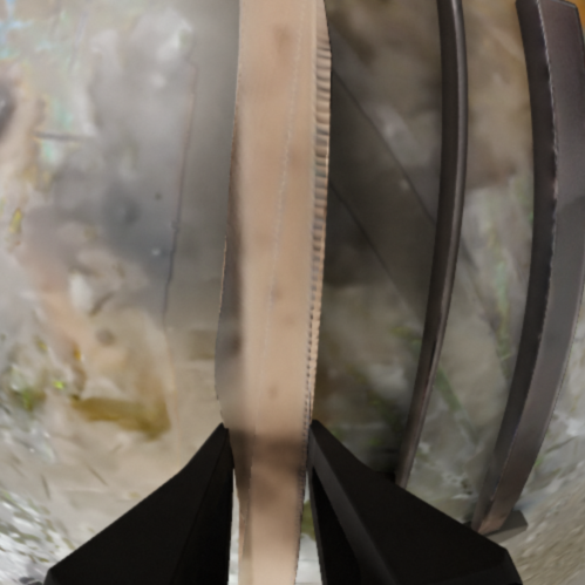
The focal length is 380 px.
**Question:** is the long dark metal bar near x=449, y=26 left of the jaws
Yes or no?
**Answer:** no

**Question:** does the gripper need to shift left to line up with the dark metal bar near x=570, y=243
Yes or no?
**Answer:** no

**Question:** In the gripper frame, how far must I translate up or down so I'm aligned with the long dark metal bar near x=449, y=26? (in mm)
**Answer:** 134 up

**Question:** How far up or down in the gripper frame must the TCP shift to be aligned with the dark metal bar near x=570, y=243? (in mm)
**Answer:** 59 up

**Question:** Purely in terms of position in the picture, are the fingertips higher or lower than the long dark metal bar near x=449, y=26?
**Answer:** lower

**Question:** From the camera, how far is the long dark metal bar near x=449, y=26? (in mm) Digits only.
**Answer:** 89

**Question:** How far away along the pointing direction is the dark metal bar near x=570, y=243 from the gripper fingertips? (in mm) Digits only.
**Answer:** 38

